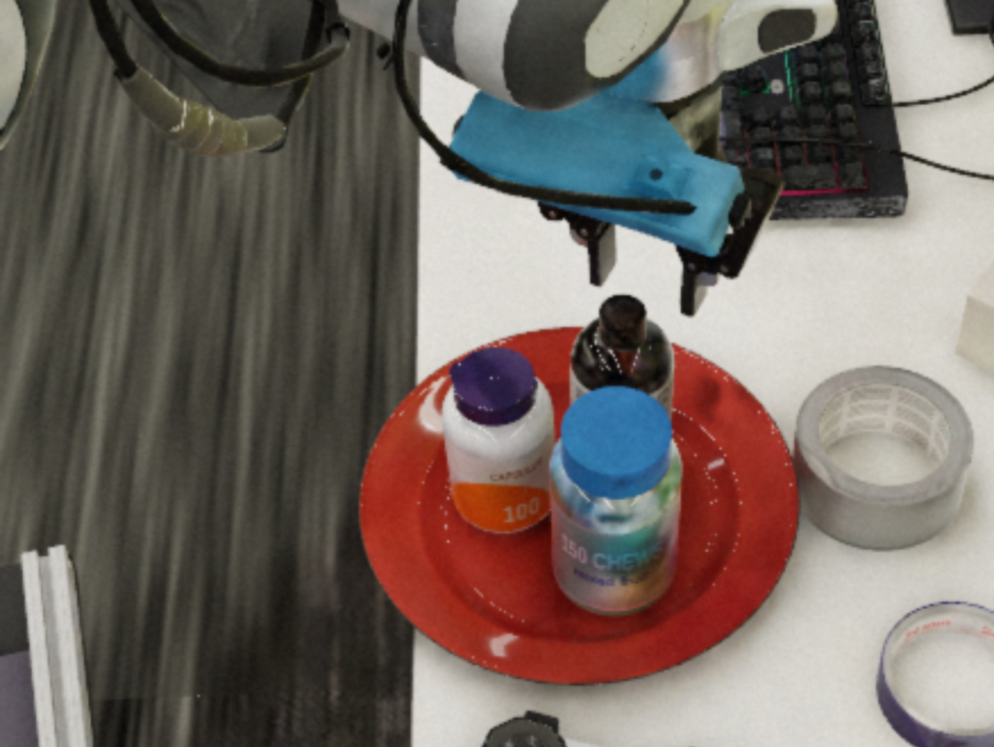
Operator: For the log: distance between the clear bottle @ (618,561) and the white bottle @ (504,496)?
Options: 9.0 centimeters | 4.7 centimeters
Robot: 9.0 centimeters
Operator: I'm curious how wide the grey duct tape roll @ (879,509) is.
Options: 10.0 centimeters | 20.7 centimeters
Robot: 10.0 centimeters
